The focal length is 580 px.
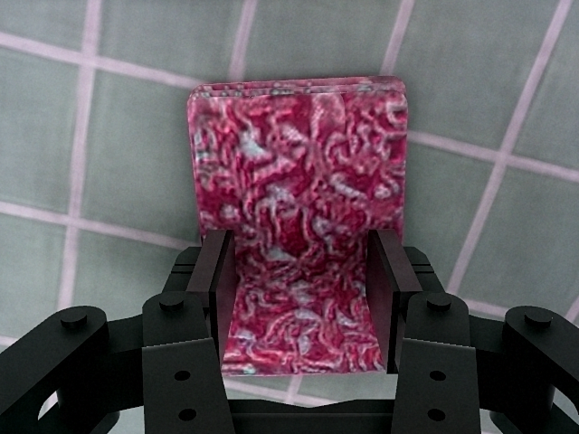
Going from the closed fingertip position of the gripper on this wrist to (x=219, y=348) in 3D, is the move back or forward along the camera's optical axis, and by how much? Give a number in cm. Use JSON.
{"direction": "back", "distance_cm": 2.7}

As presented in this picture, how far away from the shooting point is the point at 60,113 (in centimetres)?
15.6

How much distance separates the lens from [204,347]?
0.319 feet

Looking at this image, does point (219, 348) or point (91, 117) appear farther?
point (91, 117)

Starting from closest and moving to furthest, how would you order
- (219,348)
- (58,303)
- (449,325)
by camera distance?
(449,325), (219,348), (58,303)

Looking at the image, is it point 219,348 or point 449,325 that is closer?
point 449,325

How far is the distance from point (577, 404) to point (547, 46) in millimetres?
94

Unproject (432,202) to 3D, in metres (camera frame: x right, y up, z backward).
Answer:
(0.041, 0.004, -0.167)

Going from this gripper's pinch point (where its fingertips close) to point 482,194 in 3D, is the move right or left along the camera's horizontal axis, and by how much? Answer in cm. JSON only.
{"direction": "right", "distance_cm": 5.2}

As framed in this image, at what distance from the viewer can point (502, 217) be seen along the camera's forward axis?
0.553 ft

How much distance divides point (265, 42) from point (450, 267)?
8.5 centimetres

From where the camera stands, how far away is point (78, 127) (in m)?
0.16

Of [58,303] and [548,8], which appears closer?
[548,8]

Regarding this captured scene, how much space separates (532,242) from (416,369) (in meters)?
0.10

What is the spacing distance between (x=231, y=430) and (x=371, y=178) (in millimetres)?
91

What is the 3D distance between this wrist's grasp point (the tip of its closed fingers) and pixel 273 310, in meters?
0.02

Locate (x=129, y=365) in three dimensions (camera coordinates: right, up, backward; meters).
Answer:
(-0.032, -0.029, -0.115)

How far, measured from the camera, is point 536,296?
0.583 ft

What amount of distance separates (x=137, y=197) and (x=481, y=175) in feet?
0.32

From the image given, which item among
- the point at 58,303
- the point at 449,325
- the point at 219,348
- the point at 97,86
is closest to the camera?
the point at 449,325

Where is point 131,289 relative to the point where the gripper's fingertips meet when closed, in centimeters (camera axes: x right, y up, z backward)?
(-5.2, -0.8, -1.9)

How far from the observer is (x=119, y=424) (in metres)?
0.20

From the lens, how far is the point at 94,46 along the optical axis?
0.493ft

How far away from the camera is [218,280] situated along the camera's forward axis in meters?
0.13

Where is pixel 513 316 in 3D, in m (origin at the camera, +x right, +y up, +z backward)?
(0.045, -0.020, -0.116)

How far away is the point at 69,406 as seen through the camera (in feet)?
0.38
